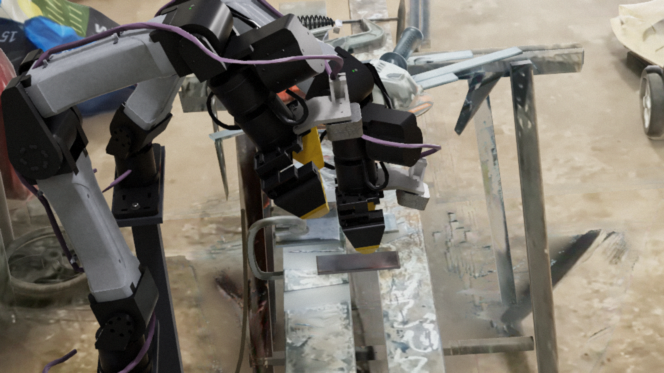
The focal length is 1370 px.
Query: How far away does the long gray flat bar at (443,56) sit from the point where this was shot? Report lengths in m. Roughly is fine. Digits only.
Result: 2.5
Query: At what distance from the camera does point (246,104) appear? Report lengths in m. Roughly is fine. Digits only.
Result: 1.5
Query: Which is farther away in this picture, point (152,270) or point (262,178)?
Result: point (152,270)
Query: Based on this photo, what's the distance between the long gray flat bar at (443,56) and point (262,178)? Report lengths in m. Roughly is fine. Digits only.
Result: 1.0
Query: How far is point (142,233) from where the picture was taken? Report lengths in m. Roughly is fine. Digits only.
Result: 2.2
Query: How far is point (152,270) to point (312,140)? Report lengths in m. Roughly is fine. Digits only.
Result: 0.7
